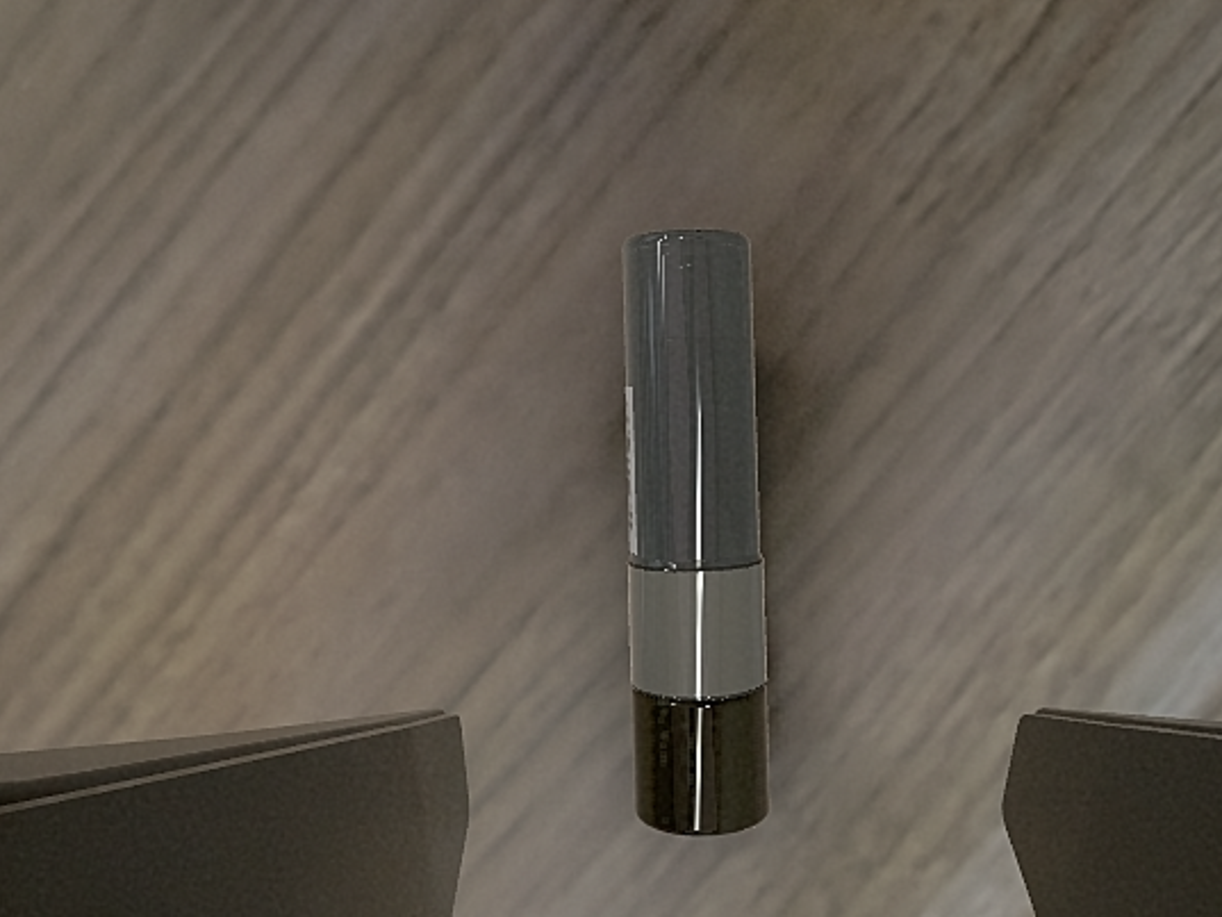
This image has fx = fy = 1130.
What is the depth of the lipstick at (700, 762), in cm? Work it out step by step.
Physical size: about 1.7 cm
Edges: (699, 700), (703, 837)
Size in pixels = sqrt((703 - 699)^2 + (837 - 700)^2) = 137 px
Depth = focal length * physical size / size in pixels = 1130 * 1.7 / 137 = 14.0 cm
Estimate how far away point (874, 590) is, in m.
0.158
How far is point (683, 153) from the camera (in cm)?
15.9
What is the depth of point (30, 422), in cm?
15.8
